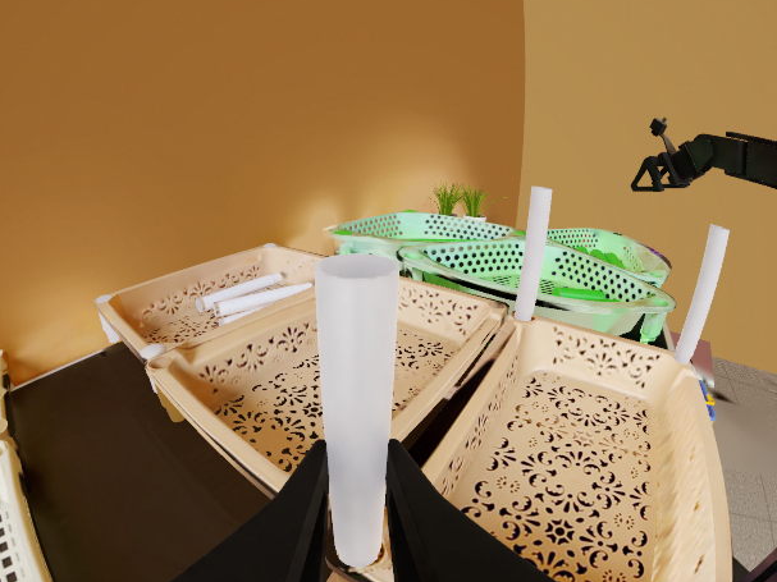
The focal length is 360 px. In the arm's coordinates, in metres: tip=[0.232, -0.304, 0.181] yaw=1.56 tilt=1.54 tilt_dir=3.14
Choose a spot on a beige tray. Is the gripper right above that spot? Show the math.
Beige tray: at (265, 356)
Where the gripper would land: (358, 565)
Offset right in the picture ≈ -0.087 m
Offset up in the picture ≈ 0.209 m
Picture right, in the arm's axes = (cos(yaw), sin(yaw)) = (cos(1.56), sin(1.56)) = (0.011, 1.000)
Picture up, in the arm's axes = (-sin(yaw), cos(yaw)) = (-1.000, 0.011)
Move = offset right · picture right + offset up · picture up = -0.087 · (0.011, 1.000) + 0.209 · (-1.000, 0.011) = (-0.210, -0.085) m
Goal = tip + move = (0.232, -0.304) + (-0.210, -0.085) = (0.022, -0.389) m
Distance to move = √((-0.210)² + (-0.085)²) = 0.227 m
Lined up (within 0.02 m)? 0.227 ≥ 0.02, so no
